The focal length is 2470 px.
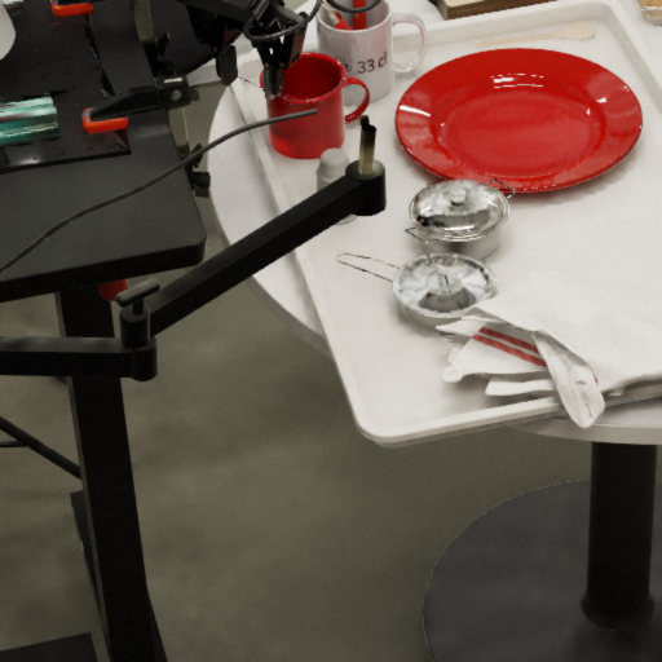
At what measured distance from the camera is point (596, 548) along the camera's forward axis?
9.685ft

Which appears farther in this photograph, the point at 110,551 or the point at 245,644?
the point at 245,644

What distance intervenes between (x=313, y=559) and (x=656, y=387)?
3.281 feet

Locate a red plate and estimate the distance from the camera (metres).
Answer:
[464,106], 2.636 metres

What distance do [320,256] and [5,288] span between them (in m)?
0.42

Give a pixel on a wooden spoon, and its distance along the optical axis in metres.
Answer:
[585, 30], 2.738 metres

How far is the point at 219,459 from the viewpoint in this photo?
3313mm

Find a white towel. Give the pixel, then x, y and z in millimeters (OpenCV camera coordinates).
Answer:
(534, 301), at (187, -27, 2269)

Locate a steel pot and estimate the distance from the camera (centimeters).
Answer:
(479, 248), 241.9 centimeters

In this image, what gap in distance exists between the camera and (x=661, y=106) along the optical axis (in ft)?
8.56

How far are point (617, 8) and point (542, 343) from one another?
63.5 centimetres

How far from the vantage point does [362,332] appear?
235.7 cm

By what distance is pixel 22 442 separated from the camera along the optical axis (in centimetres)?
318.8

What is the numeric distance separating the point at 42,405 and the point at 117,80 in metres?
1.14

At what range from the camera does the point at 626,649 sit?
9.804ft

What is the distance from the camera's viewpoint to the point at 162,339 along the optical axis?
351.1 cm

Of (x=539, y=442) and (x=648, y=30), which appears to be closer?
(x=648, y=30)

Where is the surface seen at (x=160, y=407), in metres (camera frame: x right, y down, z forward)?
(-0.234, 0.106, 3.398)

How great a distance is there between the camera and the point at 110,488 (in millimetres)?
2662

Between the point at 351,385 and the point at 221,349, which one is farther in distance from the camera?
the point at 221,349

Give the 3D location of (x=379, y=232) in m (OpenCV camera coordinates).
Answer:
(0.049, -0.099, 2.477)
